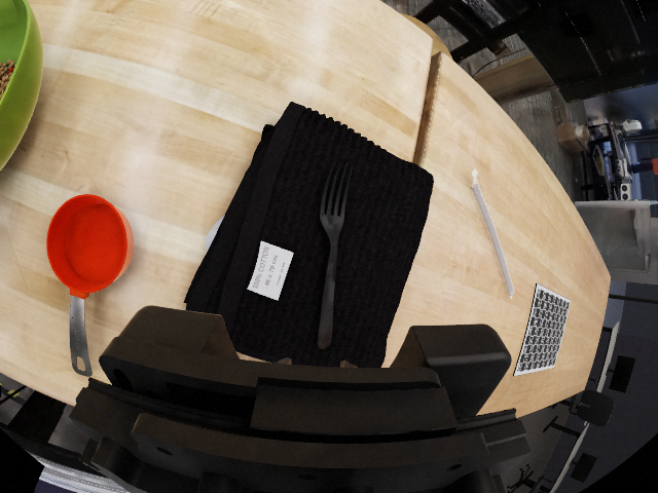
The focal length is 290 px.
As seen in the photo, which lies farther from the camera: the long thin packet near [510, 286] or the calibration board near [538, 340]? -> The farther one is the calibration board.
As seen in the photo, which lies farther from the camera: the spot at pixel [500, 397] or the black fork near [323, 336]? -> The farther one is the spot at pixel [500, 397].
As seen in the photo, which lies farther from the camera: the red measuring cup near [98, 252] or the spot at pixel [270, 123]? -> The farther one is the spot at pixel [270, 123].
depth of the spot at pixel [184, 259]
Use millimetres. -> About 224 millimetres.
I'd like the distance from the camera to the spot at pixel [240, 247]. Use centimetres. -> 21.8 centimetres or so.
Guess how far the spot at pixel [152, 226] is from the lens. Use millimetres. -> I'd say 211 millimetres.
